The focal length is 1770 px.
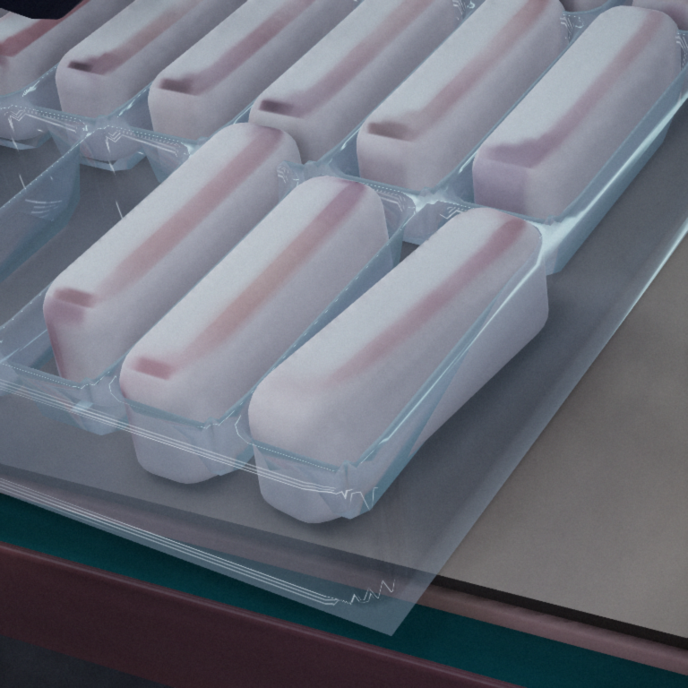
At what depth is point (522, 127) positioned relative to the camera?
0.53 metres

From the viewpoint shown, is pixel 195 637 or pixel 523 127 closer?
pixel 195 637

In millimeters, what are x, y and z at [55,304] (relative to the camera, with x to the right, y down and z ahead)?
(-81, -11, 496)

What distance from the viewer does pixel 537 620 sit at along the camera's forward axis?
43.3cm

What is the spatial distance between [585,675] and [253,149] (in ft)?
0.66

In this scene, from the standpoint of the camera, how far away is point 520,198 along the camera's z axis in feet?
1.70

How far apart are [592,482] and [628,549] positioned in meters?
0.03

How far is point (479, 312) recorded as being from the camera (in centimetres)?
47.6

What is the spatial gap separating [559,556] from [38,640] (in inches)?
6.20

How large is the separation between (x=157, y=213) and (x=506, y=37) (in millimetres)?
136

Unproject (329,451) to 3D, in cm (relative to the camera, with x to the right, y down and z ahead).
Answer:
(-0.4, 2.7, 44.4)

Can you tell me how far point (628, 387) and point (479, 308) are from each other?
0.05m

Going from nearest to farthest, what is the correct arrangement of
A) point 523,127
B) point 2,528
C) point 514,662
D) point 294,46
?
point 514,662 < point 2,528 < point 523,127 < point 294,46

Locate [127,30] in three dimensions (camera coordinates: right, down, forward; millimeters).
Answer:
(-75, -109, 612)

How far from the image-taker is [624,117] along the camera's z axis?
548mm

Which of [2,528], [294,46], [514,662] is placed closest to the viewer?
[514,662]

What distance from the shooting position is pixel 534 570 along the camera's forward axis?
1.441ft

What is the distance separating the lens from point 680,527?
44.5cm

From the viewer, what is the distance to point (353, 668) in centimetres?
44.4

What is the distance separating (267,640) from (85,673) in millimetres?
1122

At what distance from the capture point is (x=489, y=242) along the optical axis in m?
0.48

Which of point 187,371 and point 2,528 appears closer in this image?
point 187,371

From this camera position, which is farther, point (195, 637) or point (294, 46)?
point (294, 46)
